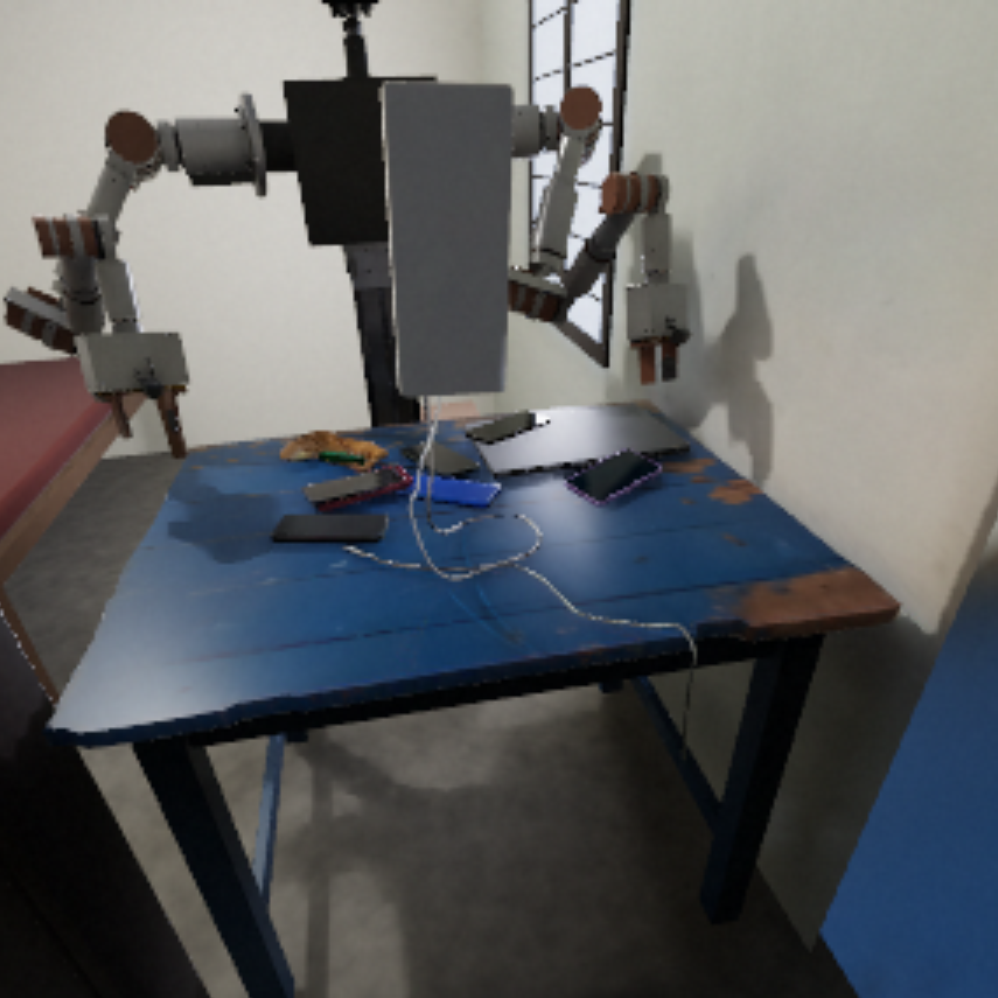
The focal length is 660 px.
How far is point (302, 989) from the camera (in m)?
1.172
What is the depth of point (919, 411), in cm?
79.1
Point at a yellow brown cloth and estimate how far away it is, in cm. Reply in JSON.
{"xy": [334, 442], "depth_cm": 125.0}
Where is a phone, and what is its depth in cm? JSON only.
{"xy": [607, 477], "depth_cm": 108.6}
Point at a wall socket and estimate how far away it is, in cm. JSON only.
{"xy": [470, 138], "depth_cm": 45.2}
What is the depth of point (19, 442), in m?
2.045
